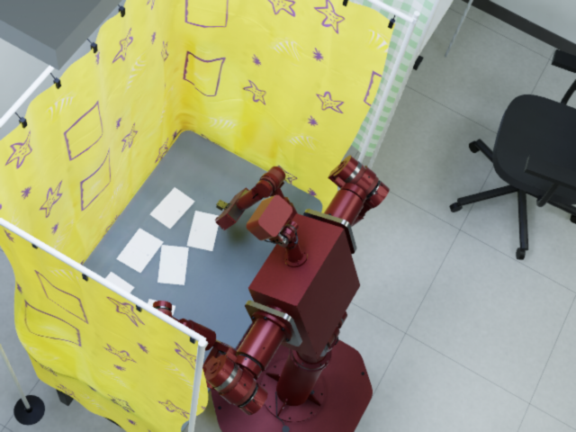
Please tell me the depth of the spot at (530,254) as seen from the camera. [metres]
About 4.13 m

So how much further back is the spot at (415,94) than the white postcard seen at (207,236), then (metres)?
About 1.34 m

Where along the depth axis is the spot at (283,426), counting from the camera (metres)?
About 3.37 m

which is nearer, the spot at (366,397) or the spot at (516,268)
The spot at (366,397)

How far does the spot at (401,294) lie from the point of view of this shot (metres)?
About 3.95 m

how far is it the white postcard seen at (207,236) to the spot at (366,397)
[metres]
About 0.93 m

